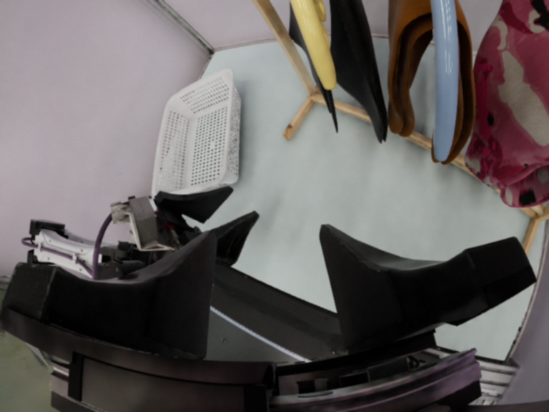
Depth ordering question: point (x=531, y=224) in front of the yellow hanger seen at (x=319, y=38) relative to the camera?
No
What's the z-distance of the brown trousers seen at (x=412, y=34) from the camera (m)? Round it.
0.10 meters
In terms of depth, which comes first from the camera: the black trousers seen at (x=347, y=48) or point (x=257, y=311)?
The black trousers seen at (x=347, y=48)
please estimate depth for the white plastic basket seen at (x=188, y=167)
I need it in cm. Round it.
70 centimeters
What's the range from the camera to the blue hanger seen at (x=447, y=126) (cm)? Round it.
9 centimeters
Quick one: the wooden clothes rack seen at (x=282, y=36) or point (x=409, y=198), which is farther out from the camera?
Point (x=409, y=198)
